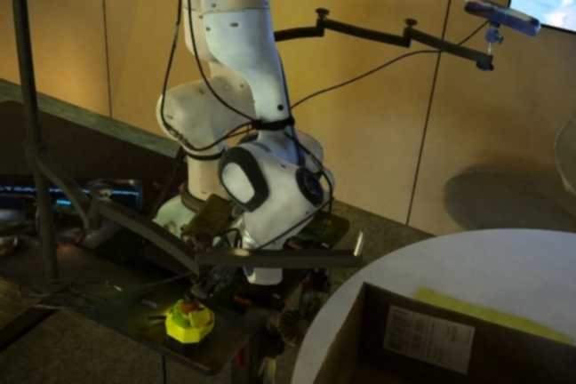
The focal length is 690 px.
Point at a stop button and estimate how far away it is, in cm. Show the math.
Position in the image: (187, 326)
Edges: (170, 347), (201, 305)
Size in pixels = √((201 - 170)² + (347 - 305)²) = 52 px
True size ≈ 9.6 cm
Distance from the camera = focal length · true size / size in pixels = 690 · 9.6 / 52 = 127.4 cm
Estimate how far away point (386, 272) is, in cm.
166.8
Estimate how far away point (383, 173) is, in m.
3.133
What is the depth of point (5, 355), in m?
2.249
